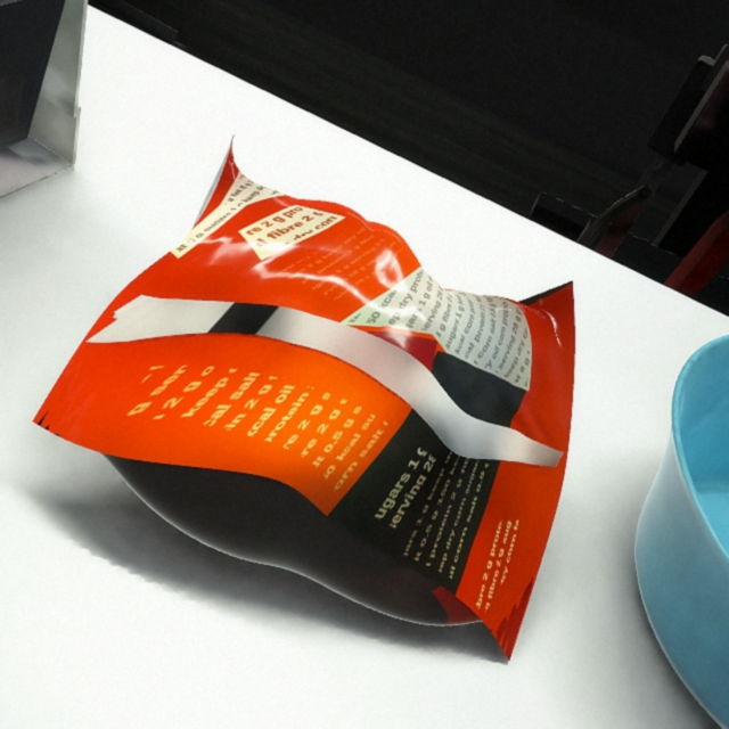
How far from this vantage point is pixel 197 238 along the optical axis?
26.2cm

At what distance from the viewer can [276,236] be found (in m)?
0.265

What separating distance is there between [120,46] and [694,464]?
347mm

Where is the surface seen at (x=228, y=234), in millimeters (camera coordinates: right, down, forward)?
(-41, -39, 264)

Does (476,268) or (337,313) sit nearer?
(337,313)

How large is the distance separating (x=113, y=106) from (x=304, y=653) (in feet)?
0.923

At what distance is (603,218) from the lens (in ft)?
2.283

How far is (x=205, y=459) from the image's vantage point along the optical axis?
0.240m

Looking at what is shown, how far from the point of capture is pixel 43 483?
268 mm

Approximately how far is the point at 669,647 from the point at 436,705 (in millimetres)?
84

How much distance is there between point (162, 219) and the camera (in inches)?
14.67

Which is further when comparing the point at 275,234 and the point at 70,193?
the point at 70,193

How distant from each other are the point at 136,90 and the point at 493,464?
0.907 ft

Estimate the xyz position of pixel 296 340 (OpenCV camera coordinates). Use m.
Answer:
(-0.019, -0.007, 0.250)

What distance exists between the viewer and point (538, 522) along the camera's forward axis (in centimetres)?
28.6

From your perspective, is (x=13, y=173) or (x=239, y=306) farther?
(x=13, y=173)

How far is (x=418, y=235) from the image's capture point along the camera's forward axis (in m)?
0.426
